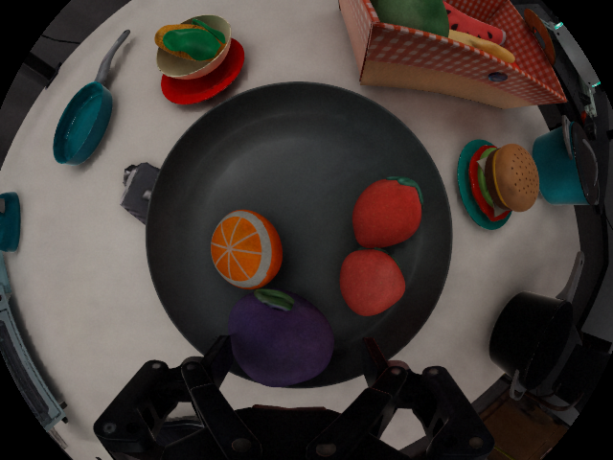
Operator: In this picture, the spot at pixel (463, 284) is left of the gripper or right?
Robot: right
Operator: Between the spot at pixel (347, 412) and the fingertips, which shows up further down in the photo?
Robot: the spot at pixel (347, 412)
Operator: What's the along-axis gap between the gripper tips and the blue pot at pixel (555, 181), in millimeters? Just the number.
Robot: 19
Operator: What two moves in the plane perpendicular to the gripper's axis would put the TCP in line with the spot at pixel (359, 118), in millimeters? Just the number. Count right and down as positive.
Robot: (52, -171)
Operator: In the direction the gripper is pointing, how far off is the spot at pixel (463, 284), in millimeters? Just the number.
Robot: 53
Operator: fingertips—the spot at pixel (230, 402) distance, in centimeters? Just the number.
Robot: 14.7
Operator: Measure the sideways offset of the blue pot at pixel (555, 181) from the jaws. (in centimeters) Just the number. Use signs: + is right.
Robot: 32.8
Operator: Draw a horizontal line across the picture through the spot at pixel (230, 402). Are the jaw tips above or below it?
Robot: above
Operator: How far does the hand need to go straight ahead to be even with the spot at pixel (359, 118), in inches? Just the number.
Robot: 1.2
